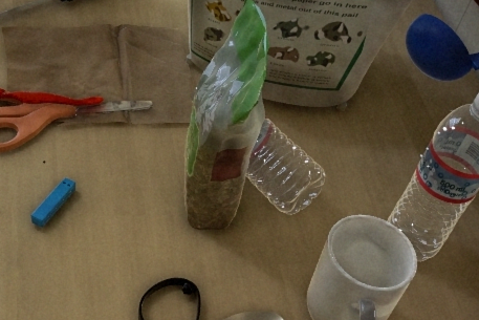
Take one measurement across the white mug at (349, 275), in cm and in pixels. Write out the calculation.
Physical span: about 7.5 cm
Edge pixels: (320, 257), (396, 304)
Apparent span = sqrt((396 - 320)^2 + (304 - 257)^2) = 89 px
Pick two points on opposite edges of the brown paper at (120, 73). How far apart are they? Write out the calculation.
Physical span: about 20.6 cm
Edge pixels: (7, 75), (190, 73)
Apparent span = sqrt((190 - 7)^2 + (75 - 73)^2) = 183 px
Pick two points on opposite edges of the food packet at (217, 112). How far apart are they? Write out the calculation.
Physical span: about 6.8 cm
Edge pixels: (191, 107), (263, 121)
Apparent span = sqrt((263 - 191)^2 + (121 - 107)^2) = 73 px
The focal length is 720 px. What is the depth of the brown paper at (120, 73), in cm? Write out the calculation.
Depth = focal length * physical span / apparent span = 720 * 20.6 / 183 = 81.0 cm
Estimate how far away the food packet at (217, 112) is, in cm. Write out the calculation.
Depth = focal length * physical span / apparent span = 720 * 6.8 / 73 = 67.1 cm
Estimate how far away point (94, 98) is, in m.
0.784
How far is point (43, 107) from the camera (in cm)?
76.4
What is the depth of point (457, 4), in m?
1.018
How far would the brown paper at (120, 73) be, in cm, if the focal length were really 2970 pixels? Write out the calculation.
Depth = focal length * physical span / apparent span = 2970 * 20.6 / 183 = 334.3 cm
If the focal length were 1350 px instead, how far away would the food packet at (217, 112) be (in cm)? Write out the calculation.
Depth = focal length * physical span / apparent span = 1350 * 6.8 / 73 = 125.8 cm
